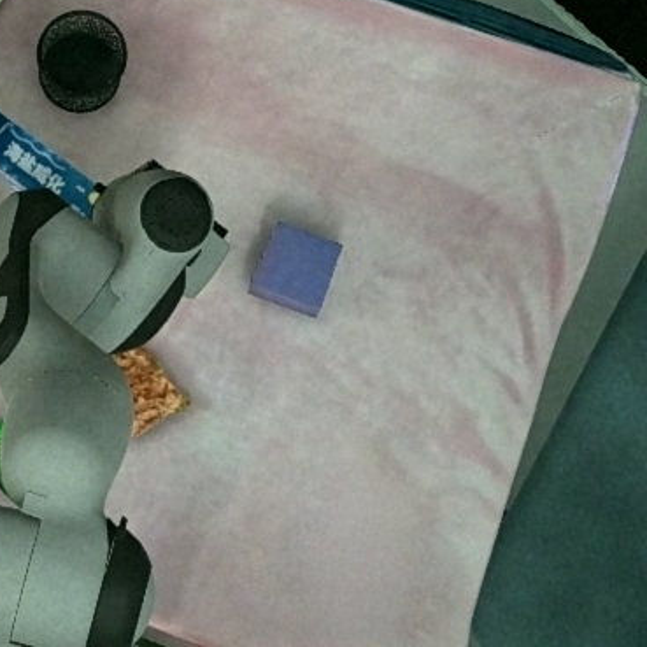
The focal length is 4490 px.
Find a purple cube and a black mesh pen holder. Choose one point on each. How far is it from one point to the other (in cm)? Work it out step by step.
Purple cube: pixel (284, 283), depth ≈ 448.5 cm
Black mesh pen holder: pixel (76, 63), depth ≈ 459.1 cm
Difference in the image plane ≈ 30.3 cm
Depth difference = 459.1 - 448.5 = 10.6 cm
Straight-line distance = sqrt(difference in the image plane^2 + depth difference^2) = sqrt(30.3^2 + 10.6^2) = 32.1 cm
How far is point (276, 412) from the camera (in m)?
4.53
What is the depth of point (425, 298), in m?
4.56
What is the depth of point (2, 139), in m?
4.38
